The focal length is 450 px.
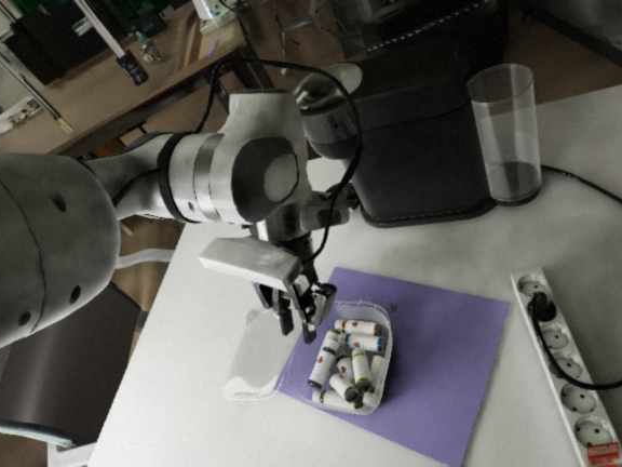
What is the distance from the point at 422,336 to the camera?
724 mm

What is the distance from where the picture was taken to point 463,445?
1.974 ft

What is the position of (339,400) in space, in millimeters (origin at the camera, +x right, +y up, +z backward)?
(44, -253, -687)

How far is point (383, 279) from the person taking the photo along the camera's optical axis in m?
0.825

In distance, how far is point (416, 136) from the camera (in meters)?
0.721

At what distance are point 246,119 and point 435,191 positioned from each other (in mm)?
447

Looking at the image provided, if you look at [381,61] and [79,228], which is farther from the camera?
[381,61]

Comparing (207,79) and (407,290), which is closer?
(407,290)

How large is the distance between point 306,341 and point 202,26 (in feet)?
5.432

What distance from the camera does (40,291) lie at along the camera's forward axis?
9.40 inches

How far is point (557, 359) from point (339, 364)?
12.25 inches

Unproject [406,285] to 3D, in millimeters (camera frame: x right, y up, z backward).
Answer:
(168, -92, -796)

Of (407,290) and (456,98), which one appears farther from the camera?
(407,290)

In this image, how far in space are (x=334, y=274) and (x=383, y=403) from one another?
274 millimetres

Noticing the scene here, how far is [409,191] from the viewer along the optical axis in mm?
822

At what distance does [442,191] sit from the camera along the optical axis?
0.805 metres

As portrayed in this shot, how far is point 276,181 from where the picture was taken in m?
0.464
